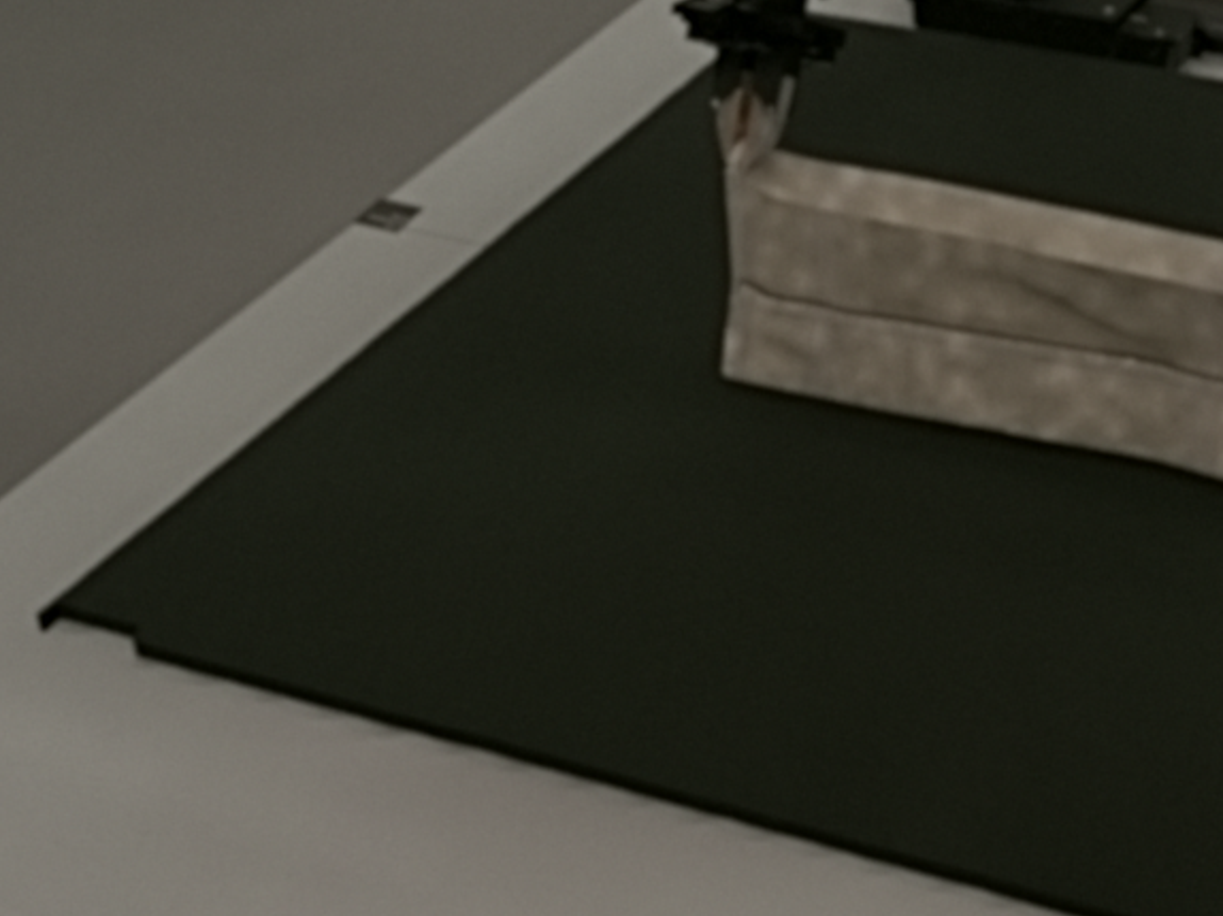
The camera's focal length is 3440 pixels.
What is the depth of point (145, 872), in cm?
206.3
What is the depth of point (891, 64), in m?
2.88
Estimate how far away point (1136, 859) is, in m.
2.00
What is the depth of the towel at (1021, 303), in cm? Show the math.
Real span ≈ 16.0 cm
Endpoints: (997, 427), (1041, 200)
Span in the image = √((1041 - 997)² + (427 - 200)²) = 231 px
Depth = focal length × real span / span in the image = 3440 × 16.0 / 231 = 238.3 cm
